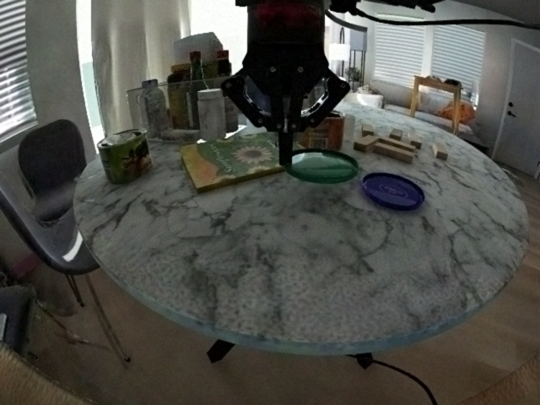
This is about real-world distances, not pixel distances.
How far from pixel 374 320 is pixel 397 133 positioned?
46.7 cm

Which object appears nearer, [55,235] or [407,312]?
[407,312]

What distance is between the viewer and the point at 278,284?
6.63 inches

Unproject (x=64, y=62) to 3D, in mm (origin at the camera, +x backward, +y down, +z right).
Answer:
(-832, -810, -1191)

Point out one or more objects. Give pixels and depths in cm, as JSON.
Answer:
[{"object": "wooden block", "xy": [405, 157], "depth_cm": 36.2}, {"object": "chair", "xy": [72, 251], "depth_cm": 58.1}, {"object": "blue lid", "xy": [380, 186], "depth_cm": 28.4}, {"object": "green magazine", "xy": [248, 151], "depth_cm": 36.3}]

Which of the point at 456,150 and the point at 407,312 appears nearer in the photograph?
the point at 407,312

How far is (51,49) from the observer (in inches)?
28.41

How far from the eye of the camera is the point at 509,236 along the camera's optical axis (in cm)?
18.9

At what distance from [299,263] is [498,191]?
0.407m

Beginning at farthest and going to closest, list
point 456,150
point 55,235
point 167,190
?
point 55,235, point 456,150, point 167,190

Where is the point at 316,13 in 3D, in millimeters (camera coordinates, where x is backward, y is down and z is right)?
(-154, -161, 40)

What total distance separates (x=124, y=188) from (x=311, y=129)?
304 millimetres

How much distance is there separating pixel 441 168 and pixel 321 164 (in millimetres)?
277

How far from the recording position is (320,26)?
6.42 inches

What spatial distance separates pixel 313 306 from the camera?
0.495 feet

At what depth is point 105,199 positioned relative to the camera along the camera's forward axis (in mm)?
274

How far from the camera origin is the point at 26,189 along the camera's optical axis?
2.892 ft

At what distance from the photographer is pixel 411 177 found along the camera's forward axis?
0.318 metres
